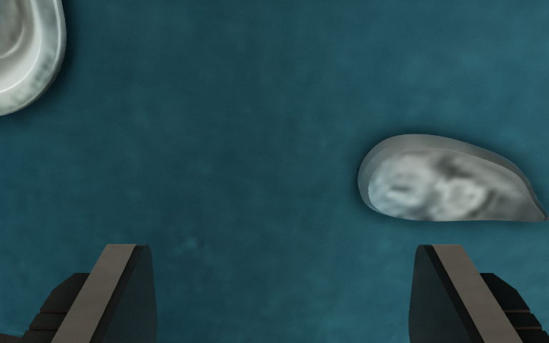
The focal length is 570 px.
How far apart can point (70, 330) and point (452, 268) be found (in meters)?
0.06

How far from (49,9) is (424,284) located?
172mm

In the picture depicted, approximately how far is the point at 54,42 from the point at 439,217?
170mm

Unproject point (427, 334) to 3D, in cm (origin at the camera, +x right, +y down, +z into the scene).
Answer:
(2.6, 2.7, 9.6)

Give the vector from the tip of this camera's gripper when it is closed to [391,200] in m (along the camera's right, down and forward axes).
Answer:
(0.048, -0.011, 0.142)

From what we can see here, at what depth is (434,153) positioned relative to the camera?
0.24 metres

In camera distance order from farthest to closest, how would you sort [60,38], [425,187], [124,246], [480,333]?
1. [425,187]
2. [60,38]
3. [124,246]
4. [480,333]

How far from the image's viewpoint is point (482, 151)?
0.24 m

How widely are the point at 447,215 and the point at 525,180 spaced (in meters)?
0.04

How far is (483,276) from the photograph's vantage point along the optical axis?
9.7cm

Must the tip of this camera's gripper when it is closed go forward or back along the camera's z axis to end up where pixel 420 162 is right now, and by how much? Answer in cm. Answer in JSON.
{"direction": "forward", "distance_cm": 13.5}

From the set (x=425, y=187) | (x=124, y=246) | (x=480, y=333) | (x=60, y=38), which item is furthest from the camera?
(x=425, y=187)

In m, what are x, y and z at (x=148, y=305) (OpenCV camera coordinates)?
(-0.022, 0.024, 0.101)

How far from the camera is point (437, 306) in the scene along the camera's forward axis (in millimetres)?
90

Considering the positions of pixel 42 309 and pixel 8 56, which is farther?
pixel 8 56

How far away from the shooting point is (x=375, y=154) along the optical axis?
239 millimetres

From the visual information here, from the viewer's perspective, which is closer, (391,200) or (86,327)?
(86,327)

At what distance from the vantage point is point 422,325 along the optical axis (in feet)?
0.33

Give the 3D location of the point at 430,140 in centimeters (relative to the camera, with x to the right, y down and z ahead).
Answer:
(6.5, -1.3, 23.7)

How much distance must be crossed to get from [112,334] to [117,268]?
0.01 meters

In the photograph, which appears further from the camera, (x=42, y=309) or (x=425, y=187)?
(x=425, y=187)

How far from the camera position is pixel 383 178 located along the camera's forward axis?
0.787ft

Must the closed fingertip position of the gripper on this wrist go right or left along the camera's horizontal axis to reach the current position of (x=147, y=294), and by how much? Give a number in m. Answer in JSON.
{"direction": "left", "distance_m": 0.024}

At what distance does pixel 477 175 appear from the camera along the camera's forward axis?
240 millimetres

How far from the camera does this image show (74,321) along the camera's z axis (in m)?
0.08

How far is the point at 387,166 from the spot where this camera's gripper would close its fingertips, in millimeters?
145
